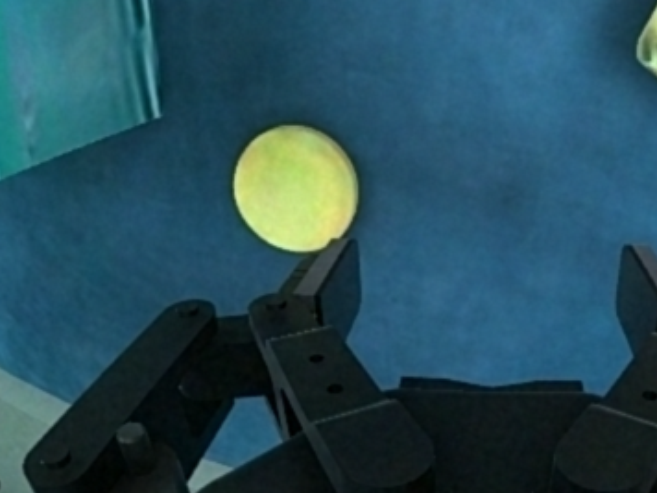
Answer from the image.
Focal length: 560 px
The spot at pixel (x=85, y=453) appears at a camera distance of 7.8 cm.
The depth of the spot at pixel (x=67, y=39) is 16.1 cm.
As for the spot at pixel (x=347, y=285) and the spot at pixel (x=406, y=464), the farther away is the spot at pixel (x=347, y=285).
Measured from the camera, the spot at pixel (x=628, y=394) is 7.2 cm away.
The camera's distance to the spot at pixel (x=288, y=451) comes out to 7.9 cm.
By my estimate, the spot at pixel (x=645, y=425) is 6.2 cm from the camera.
The vector from the spot at pixel (x=347, y=285) to the spot at pixel (x=67, y=39) has a length of 11.7 cm.
